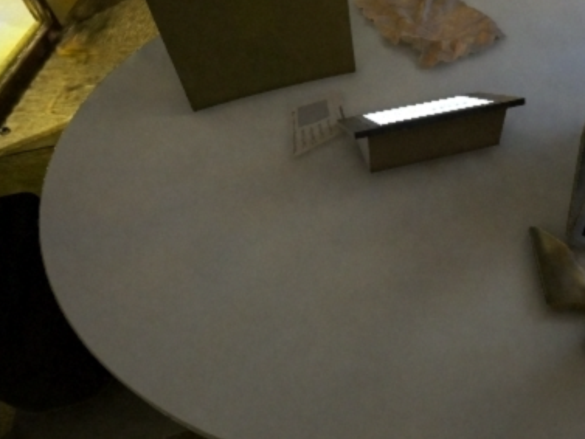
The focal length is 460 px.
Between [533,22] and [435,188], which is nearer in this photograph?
[435,188]

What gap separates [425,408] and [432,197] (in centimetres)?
35.2

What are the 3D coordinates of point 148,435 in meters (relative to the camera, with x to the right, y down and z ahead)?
(-0.235, 0.377, 0.903)

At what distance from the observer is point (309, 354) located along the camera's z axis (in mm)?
634

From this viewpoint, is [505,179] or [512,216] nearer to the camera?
[512,216]

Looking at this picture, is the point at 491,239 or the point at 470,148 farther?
the point at 470,148

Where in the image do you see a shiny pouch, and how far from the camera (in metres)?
(560, 289), 0.578 metres

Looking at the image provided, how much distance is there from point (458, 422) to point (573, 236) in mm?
337

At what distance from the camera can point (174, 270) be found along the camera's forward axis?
0.774m

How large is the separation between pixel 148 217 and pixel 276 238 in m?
0.227

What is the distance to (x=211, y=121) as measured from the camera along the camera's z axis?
100.4 cm

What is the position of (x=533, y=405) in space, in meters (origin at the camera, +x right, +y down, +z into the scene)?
(0.295, 0.230, 0.519)

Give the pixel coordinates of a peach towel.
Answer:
(430, 27)

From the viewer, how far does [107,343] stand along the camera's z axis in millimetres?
715

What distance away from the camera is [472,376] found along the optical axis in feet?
1.837

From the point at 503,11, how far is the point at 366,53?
401mm

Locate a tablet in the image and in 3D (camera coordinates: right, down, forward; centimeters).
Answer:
[393, 138], at (17.5, -13.8, 76.8)

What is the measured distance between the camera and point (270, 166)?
34.88 inches

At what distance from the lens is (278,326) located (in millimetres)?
671

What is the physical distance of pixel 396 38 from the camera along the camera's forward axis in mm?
1073
